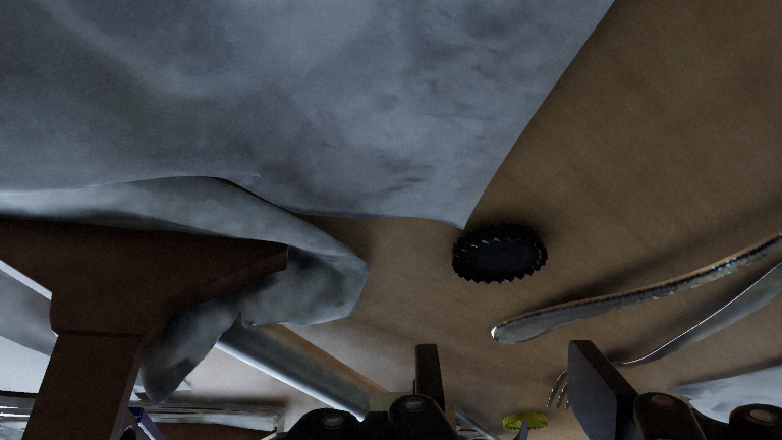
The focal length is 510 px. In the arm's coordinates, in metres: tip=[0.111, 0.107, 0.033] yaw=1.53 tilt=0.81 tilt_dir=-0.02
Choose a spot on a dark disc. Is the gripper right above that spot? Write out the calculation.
Dark disc: at (502, 262)
Where the gripper would land: (487, 272)
Offset right in the picture: about 0.004 m
Offset up in the picture: about 0.007 m
Picture right, in the arm's axes = (cos(yaw), sin(yaw)) = (cos(1.53), sin(1.53)) = (0.041, 0.999)
Picture up, in the arm's axes = (-sin(yaw), cos(yaw)) = (-0.999, 0.041)
Move = offset right * picture right + offset up * picture up = 0.004 * (0.041, 0.999) + 0.007 * (-0.999, 0.041) = (-0.007, 0.004) m
New position = tip + move = (0.111, 0.107) + (-0.007, 0.004) = (0.104, 0.111) m
Distance to move = sqrt((-0.007)^2 + 0.004^2) = 0.008 m
Lined up (within 0.02 m)? 0.008 < 0.02, so yes
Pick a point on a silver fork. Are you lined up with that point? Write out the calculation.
Silver fork: at (751, 295)
Where the gripper would land: (487, 272)
Offset right in the picture: about 0.106 m
Offset up in the picture: about -0.025 m
Picture right, in the arm's axes = (cos(yaw), sin(yaw)) = (cos(1.53), sin(1.53)) = (0.041, 0.999)
Picture up, in the arm's axes = (-sin(yaw), cos(yaw)) = (-0.999, 0.041)
Move = offset right * picture right + offset up * picture up = 0.106 * (0.041, 0.999) + (-0.025) * (-0.999, 0.041) = (0.029, 0.105) m
New position = tip + move = (0.111, 0.107) + (0.029, 0.105) = (0.140, 0.212) m
Distance to move = sqrt(0.029^2 + 0.105^2) = 0.109 m
Lined up (within 0.02 m)? 0.109 >= 0.02, so no
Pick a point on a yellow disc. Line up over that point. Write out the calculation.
Yellow disc: at (516, 421)
Where the gripper would land: (487, 272)
Offset right in the picture: about 0.048 m
Offset up in the picture: about -0.230 m
Picture right, in the arm's axes = (cos(yaw), sin(yaw)) = (cos(1.53), sin(1.53)) = (0.041, 0.999)
Picture up, in the arm's axes = (-sin(yaw), cos(yaw)) = (-0.999, 0.041)
Move = offset right * picture right + offset up * picture up = 0.048 * (0.041, 0.999) + (-0.230) * (-0.999, 0.041) = (0.232, 0.039) m
New position = tip + move = (0.111, 0.107) + (0.232, 0.039) = (0.343, 0.146) m
Distance to move = sqrt(0.232^2 + 0.039^2) = 0.235 m
Lined up before moving (within 0.02 m)? 0.235 >= 0.02, so no
